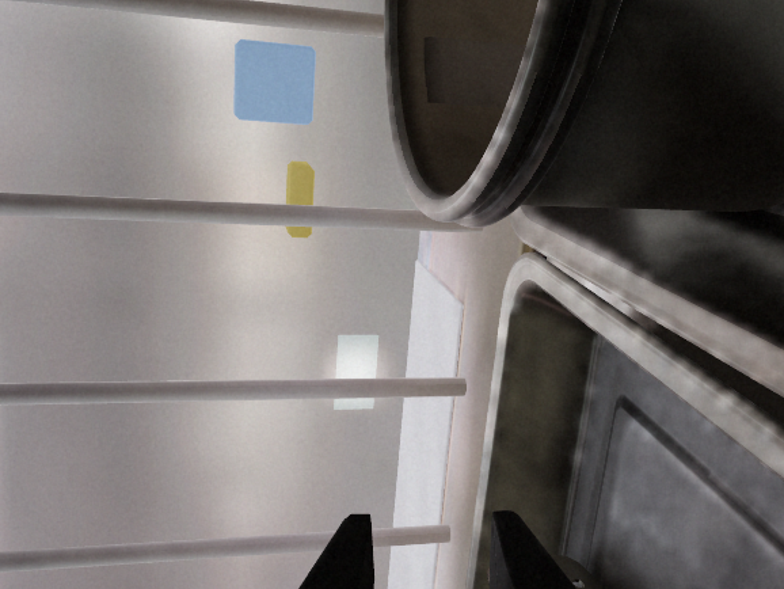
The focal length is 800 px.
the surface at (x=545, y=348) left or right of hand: Right
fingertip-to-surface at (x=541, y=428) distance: 26.7 cm
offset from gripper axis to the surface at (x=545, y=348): 5.6 cm to the right, 10.6 cm down
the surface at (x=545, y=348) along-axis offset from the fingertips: 22.6 cm
